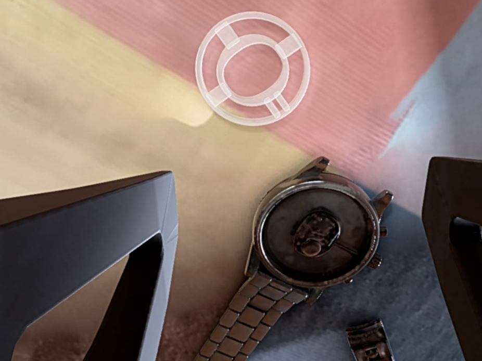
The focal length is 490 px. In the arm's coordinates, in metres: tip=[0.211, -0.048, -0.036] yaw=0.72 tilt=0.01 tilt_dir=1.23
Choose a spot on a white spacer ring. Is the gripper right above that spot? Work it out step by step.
White spacer ring: pixel (225, 34)
Going straight down, the gripper lands at: (285, 103)
Error right in the image ≈ -0.018 m
Error up in the image ≈ 0.021 m
Image right, in the arm's axes = (cos(yaw), sin(yaw)) = (cos(0.72), sin(0.72)) = (0.752, 0.659)
Image up, in the arm's axes = (-sin(yaw), cos(yaw)) = (-0.659, 0.752)
Move = error right × image right + error up × image up = -0.018 × (0.752, 0.659) + 0.021 × (-0.659, 0.752) = (-0.027, 0.004) m
Target = tip + move = (0.211, -0.048) + (-0.027, 0.004) = (0.184, -0.044) m
Distance to move = √((-0.027)² + 0.004²) = 0.027 m
Lined up (within 0.02 m)? 0.027 ≥ 0.02, so no
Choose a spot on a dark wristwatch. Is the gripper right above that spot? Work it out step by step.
Dark wristwatch: pixel (315, 217)
Going straight down, the gripper lands at: (285, 103)
Error right in the image ≈ 0.010 m
Error up in the image ≈ -0.038 m
Image right, in the arm's axes = (cos(yaw), sin(yaw)) = (cos(0.72), sin(0.72)) = (0.752, 0.659)
Image up, in the arm's axes = (-sin(yaw), cos(yaw)) = (-0.659, 0.752)
Move = error right × image right + error up × image up = 0.010 × (0.752, 0.659) + (-0.038) × (-0.659, 0.752) = (0.033, -0.022) m
Target = tip + move = (0.211, -0.048) + (0.033, -0.022) = (0.244, -0.070) m
Distance to move = √(0.033² + (-0.022)²) = 0.040 m
Lined up (within 0.02 m)? 0.040 ≥ 0.02, so no
